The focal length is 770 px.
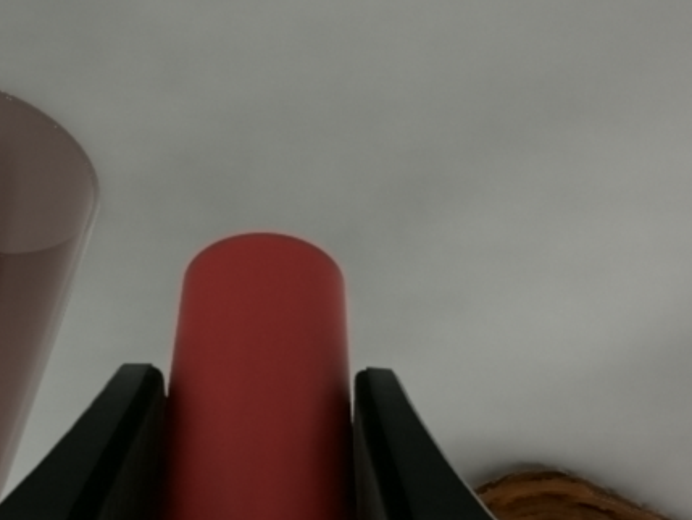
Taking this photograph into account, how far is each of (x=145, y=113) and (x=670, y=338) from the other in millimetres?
189

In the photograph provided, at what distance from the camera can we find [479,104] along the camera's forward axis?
194mm

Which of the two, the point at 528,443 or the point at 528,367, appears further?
the point at 528,443

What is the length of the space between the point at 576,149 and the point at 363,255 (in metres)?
0.07

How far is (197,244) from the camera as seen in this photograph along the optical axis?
232mm

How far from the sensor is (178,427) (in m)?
0.10

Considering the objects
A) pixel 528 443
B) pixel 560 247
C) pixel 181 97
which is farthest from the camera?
pixel 528 443

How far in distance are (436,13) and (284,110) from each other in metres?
0.04

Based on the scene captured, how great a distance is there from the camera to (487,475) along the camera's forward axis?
34.8 cm

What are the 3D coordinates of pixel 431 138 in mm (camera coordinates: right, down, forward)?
(22, -32, 202)

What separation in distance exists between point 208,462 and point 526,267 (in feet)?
0.54

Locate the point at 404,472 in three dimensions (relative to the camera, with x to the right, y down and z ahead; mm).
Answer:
(6, 24, 88)

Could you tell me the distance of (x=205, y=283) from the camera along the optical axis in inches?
4.68

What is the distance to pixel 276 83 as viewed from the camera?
0.19 meters

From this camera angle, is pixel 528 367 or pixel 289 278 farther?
pixel 528 367

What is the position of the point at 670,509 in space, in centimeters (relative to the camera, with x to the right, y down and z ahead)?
(14.8, 11.4, 37.4)

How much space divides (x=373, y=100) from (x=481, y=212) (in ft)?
0.17

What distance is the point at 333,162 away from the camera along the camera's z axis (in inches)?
8.19

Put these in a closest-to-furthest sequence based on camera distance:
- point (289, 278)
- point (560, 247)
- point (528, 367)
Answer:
point (289, 278) < point (560, 247) < point (528, 367)

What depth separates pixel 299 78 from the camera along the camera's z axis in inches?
7.36

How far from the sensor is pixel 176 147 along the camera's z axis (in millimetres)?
203

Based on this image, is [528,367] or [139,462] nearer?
[139,462]
